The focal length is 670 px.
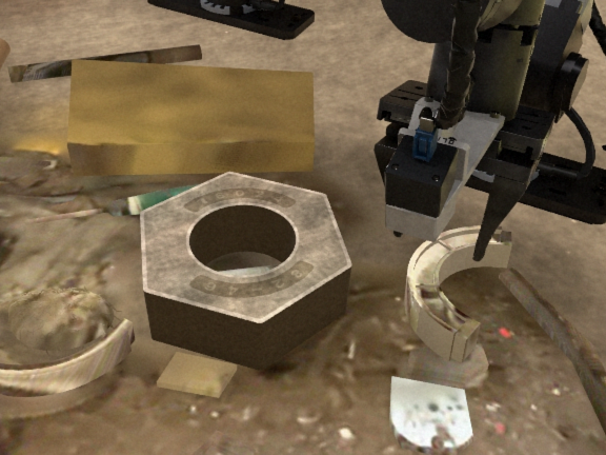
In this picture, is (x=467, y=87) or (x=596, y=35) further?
(x=596, y=35)

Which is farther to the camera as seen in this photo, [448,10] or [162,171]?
[162,171]

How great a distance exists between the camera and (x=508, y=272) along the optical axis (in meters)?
0.485

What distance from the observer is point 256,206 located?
47.0 cm

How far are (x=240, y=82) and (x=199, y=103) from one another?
0.053m

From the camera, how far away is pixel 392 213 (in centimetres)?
35.0

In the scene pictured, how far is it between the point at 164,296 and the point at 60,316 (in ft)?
0.222

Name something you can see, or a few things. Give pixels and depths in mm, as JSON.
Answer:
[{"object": "flat white fragment", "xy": [444, 427], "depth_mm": 387}, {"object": "hexagonal metal block", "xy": [201, 235], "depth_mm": 466}, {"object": "yellow rectangular block", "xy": [223, 132], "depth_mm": 566}, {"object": "curved half ring", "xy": [425, 318], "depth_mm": 419}]

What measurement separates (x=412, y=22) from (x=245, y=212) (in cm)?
20.5

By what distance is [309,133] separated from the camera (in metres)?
0.570

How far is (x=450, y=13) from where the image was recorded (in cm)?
30.1

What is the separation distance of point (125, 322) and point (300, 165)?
0.775 feet

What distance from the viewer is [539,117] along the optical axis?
1.344 feet

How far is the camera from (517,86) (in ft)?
1.266

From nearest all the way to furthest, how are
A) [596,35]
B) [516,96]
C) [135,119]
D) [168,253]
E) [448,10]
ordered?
[448,10], [516,96], [168,253], [596,35], [135,119]

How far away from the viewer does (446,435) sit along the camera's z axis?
383mm

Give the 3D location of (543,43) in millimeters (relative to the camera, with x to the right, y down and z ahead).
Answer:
(170, -130, 465)

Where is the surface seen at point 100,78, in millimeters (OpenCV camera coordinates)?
(-186, -137, 624)
